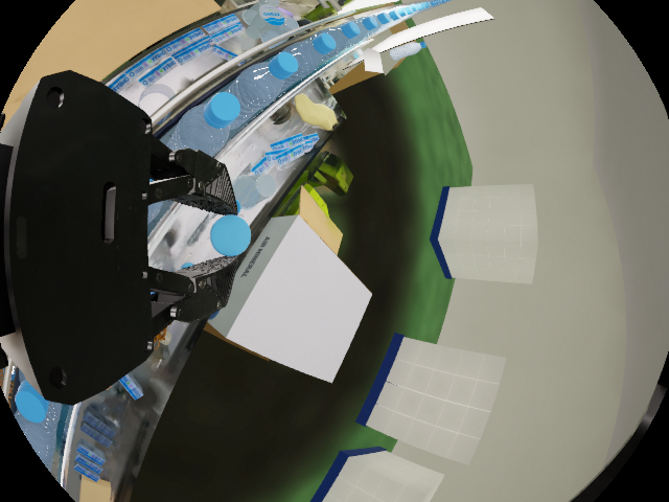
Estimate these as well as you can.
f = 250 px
What distance lies between the white carton box located at [322, 315] and the tips of the gripper? Report lengths in inches. Answer: 14.2 in
